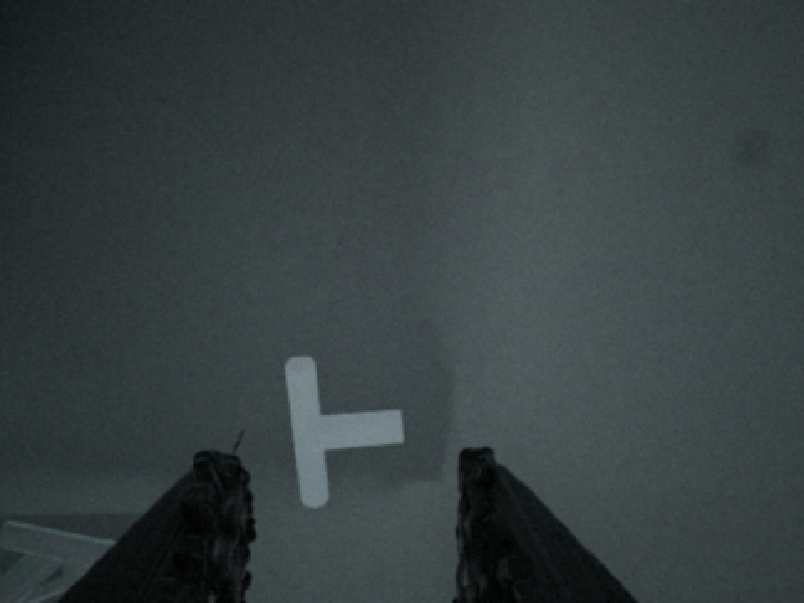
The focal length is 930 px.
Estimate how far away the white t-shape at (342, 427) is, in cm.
10.2
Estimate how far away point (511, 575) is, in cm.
6.9
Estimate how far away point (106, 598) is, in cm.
6.3
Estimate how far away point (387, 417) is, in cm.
10.3
